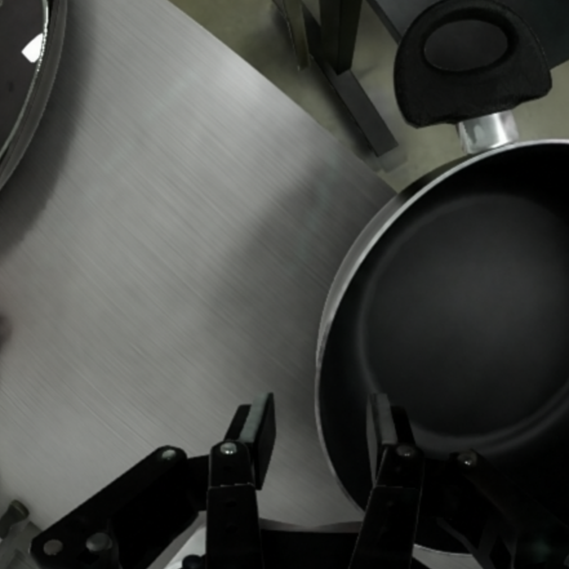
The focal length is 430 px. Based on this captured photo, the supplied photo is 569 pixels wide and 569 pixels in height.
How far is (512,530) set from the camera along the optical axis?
8.0cm

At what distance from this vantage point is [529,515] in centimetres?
8.2

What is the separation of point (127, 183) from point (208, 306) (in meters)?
0.106

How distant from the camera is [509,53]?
154mm

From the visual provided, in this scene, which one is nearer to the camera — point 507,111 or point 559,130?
point 507,111

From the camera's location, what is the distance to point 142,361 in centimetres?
31.7

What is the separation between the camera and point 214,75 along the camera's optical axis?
26.7 cm

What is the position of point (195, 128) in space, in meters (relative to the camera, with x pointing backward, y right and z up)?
(-0.276, -0.063, 0.106)

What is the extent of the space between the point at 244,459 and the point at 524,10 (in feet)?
0.919

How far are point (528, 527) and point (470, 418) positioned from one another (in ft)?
0.780

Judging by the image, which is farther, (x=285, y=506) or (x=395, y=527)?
(x=285, y=506)

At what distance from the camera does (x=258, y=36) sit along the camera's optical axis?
1107 millimetres

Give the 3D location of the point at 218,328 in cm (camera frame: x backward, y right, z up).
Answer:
(-30.4, -4.7, -3.2)

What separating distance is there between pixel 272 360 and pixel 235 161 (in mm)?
141

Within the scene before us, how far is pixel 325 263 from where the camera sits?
0.286 metres

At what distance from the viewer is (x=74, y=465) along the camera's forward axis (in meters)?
0.353

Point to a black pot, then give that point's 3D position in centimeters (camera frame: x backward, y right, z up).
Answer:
[541,336], at (-27.6, 19.0, -4.1)

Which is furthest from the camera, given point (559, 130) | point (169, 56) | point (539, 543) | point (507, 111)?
point (559, 130)
